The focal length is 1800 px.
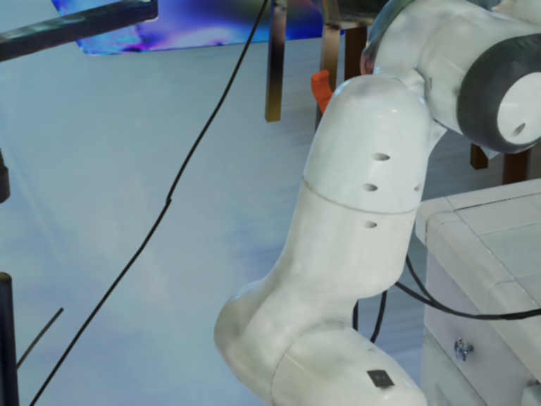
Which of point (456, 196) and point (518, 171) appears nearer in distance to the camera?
point (456, 196)

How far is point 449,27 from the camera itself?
1619mm

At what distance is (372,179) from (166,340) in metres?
2.251

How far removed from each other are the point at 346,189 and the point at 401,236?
7.4 cm

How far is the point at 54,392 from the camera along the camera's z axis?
3651 mm

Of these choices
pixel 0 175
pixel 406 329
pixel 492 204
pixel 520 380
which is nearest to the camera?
pixel 0 175

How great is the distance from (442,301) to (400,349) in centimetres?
127.2

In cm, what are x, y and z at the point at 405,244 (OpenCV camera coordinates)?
(12.4, 3.8, 165.4)

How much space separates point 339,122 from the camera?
160.5 centimetres

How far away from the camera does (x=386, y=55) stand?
1662 millimetres

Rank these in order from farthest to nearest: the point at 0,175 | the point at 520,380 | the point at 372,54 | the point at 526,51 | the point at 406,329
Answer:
the point at 406,329 → the point at 520,380 → the point at 0,175 → the point at 372,54 → the point at 526,51

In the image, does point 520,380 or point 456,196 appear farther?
point 456,196

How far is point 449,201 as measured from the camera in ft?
8.237

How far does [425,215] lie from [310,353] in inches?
33.00

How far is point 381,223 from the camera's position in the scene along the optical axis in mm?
1619

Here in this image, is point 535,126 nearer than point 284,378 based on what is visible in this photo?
Yes

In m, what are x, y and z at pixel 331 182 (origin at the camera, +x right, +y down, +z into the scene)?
(0.054, -0.018, 1.613)

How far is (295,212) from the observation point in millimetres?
1665

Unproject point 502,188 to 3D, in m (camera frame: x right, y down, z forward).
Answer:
(0.327, -0.020, 2.540)

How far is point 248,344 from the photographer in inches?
67.92

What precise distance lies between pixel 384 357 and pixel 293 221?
0.152 m

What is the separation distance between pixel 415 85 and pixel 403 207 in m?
0.110

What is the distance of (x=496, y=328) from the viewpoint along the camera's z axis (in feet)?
7.646
